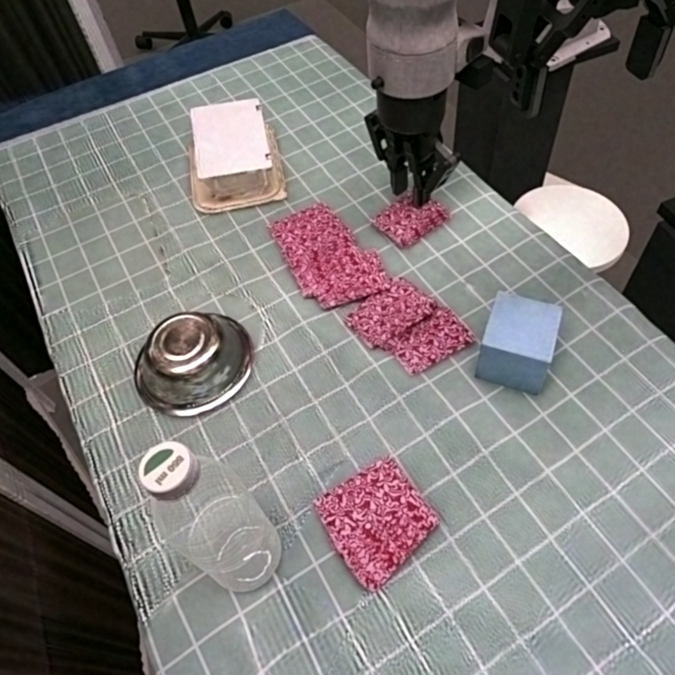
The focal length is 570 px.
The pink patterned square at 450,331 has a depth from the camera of 25.2 inches.
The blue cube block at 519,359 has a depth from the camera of 21.7 inches.
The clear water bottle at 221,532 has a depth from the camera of 15.6 inches.
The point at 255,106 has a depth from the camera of 31.7 inches.
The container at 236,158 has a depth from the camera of 29.8 inches.
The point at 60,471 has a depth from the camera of 43.8 inches.
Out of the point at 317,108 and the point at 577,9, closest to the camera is the point at 577,9.
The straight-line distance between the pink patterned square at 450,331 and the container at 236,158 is 14.6 inches.
